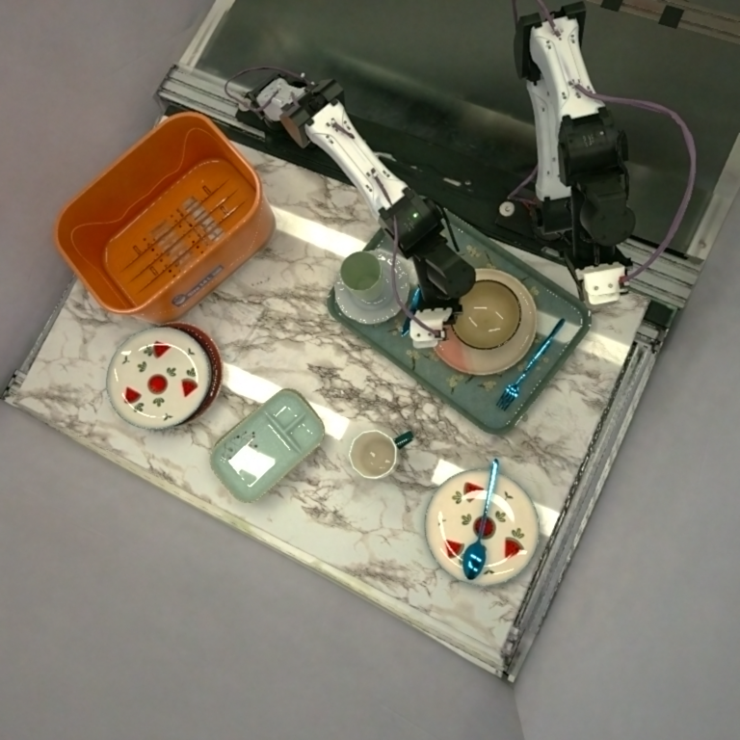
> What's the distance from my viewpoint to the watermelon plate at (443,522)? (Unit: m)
1.21 m
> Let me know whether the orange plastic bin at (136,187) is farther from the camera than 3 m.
nope
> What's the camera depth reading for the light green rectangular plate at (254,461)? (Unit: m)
1.26 m
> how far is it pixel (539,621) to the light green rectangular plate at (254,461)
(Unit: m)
0.60 m
